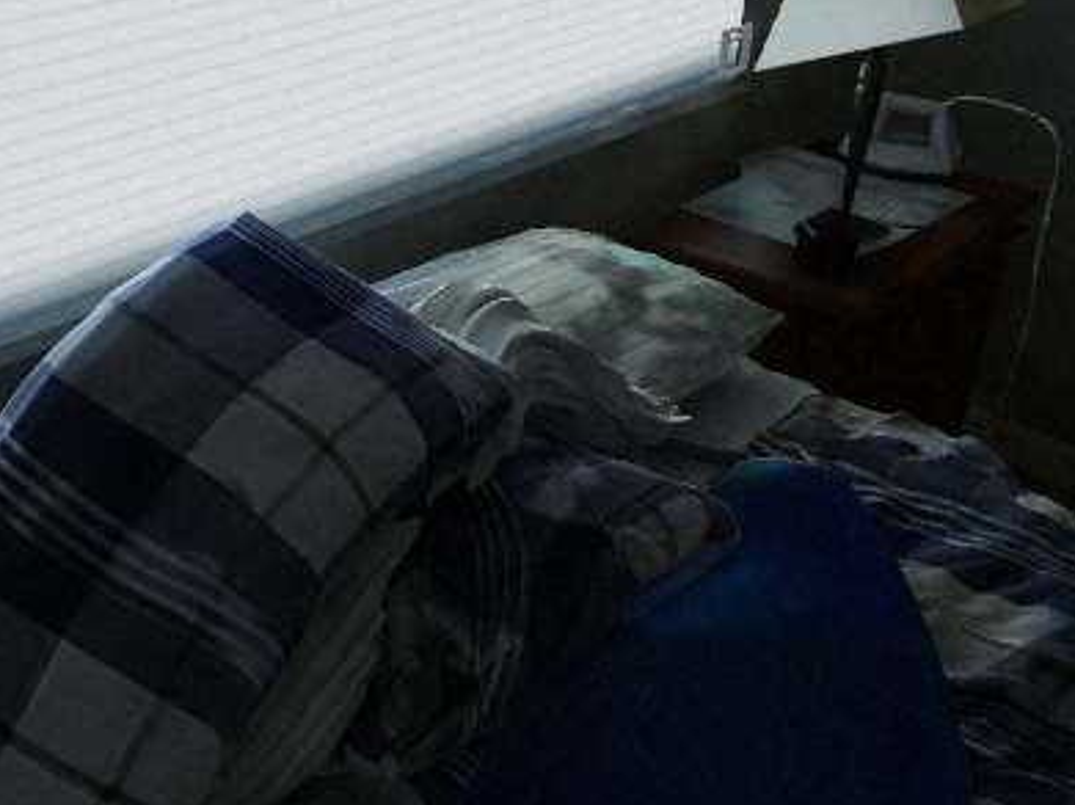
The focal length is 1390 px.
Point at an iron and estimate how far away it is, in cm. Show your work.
Location: (933, 153)
Edge pixels: (906, 181), (927, 99)
Size in pixels = sqrt((927 - 906)^2 + (181 - 99)^2) = 85 px
True size: about 13.9 cm
Depth = focal length * true size / size in pixels = 1390 * 13.9 / 85 = 227.3 cm
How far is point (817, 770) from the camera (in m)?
1.11
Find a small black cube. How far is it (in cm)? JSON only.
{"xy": [831, 249], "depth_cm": 204.5}
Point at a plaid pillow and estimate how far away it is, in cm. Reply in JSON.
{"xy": [536, 549], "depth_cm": 122.3}
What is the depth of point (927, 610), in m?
1.32
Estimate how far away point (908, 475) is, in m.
1.49
